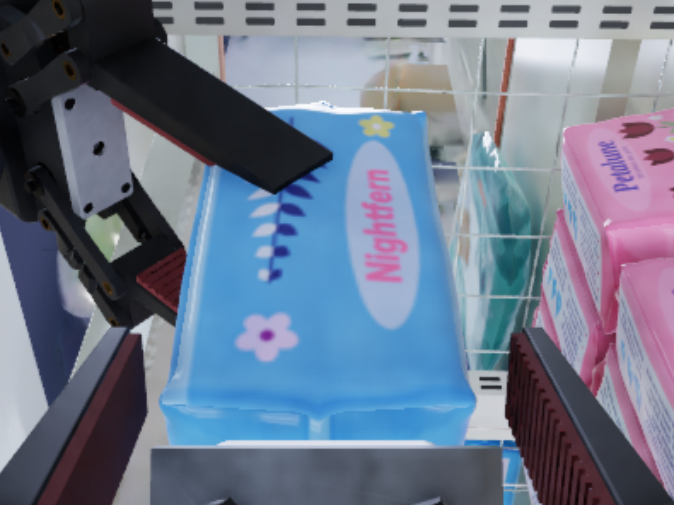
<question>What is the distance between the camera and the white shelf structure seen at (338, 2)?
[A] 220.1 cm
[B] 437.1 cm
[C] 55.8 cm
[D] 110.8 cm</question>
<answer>[C] 55.8 cm</answer>
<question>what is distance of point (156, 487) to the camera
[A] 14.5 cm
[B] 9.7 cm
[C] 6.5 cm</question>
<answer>[C] 6.5 cm</answer>
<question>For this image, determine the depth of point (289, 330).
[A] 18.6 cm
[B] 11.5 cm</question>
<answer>[A] 18.6 cm</answer>
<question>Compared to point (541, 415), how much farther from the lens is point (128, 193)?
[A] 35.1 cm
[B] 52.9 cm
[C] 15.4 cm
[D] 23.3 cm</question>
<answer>[C] 15.4 cm</answer>
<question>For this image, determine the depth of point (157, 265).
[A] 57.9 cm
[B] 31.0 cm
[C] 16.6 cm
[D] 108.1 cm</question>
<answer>[B] 31.0 cm</answer>
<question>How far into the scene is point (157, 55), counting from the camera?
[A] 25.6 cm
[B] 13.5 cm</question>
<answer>[A] 25.6 cm</answer>
